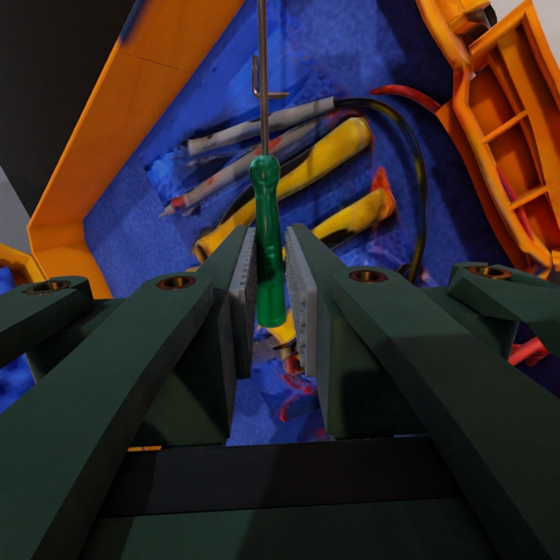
Of the pair the green handled screwdriver seen at (x=271, y=301) and the spot at (x=97, y=282), the one farther out is the spot at (x=97, y=282).
From the lens, the spot at (x=479, y=260) is about 135 mm away.
Relative to the camera, the spot at (x=262, y=77) sits at a depth of 99 mm.
Seen from the camera, the spot at (x=105, y=536) lies at a depth of 19 mm.
In camera coordinates, the spot at (x=374, y=336) has a depth of 35 mm.
Looking through the camera, the spot at (x=0, y=143) is about 516 mm away.
The distance between the lens and the spot at (x=283, y=175) is 156 mm.
